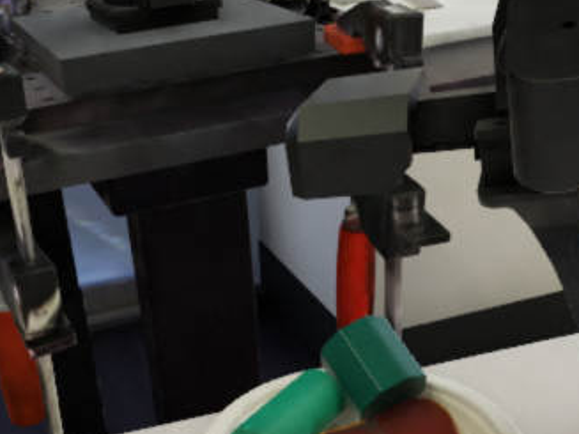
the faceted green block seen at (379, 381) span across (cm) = 3.8
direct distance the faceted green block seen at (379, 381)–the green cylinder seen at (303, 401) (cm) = 3.8
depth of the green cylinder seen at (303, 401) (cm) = 45.5
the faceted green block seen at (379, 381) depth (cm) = 45.4
